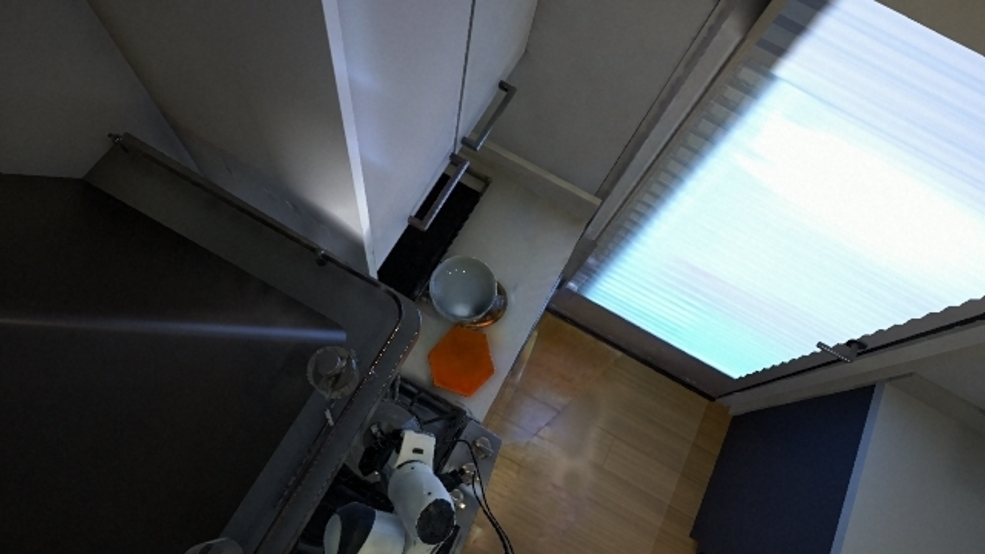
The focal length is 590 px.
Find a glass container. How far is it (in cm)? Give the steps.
Location: (342, 374)
Endpoints: (315, 387), (355, 353)
Size in the image = √((355 - 315)² + (387 - 353)²) = 52 px
Physical size ≈ 5.9 cm
Distance = focal length · physical size / size in the image = 590 · 5.9 / 52 = 66.9 cm
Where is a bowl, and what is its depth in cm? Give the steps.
Location: (454, 294)
Endpoints: (429, 288), (497, 288)
Size in the image = 497 - 429 = 68 px
Physical size ≈ 17.9 cm
Distance = focal length · physical size / size in the image = 590 · 17.9 / 68 = 155.3 cm
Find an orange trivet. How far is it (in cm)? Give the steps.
Location: (462, 354)
Endpoints: (437, 386), (486, 337)
Size in the image = √((486 - 437)² + (386 - 337)²) = 69 px
Physical size ≈ 18.2 cm
Distance = focal length · physical size / size in the image = 590 · 18.2 / 69 = 155.6 cm
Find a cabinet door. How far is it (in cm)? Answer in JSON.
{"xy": [504, 25], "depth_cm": 102.3}
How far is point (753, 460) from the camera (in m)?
2.193
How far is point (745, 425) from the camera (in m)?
2.390
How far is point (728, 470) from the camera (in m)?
2.331
